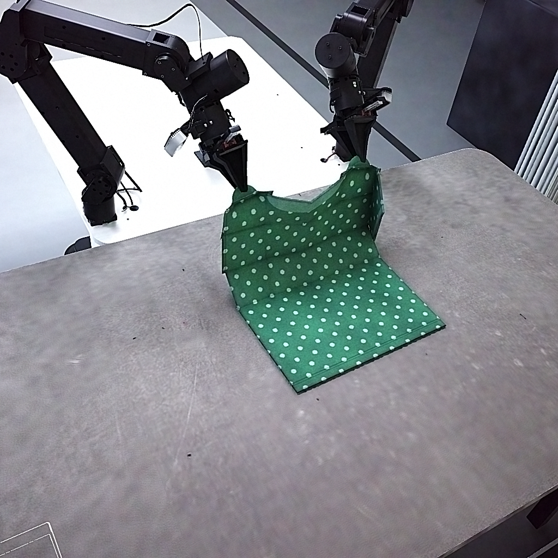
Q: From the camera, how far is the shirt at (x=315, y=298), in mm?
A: 1166
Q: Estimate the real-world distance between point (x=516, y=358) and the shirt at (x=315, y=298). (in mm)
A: 370
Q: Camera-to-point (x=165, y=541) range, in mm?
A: 830
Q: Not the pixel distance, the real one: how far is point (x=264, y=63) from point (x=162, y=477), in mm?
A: 1270
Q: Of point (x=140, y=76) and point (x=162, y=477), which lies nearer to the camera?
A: point (x=162, y=477)
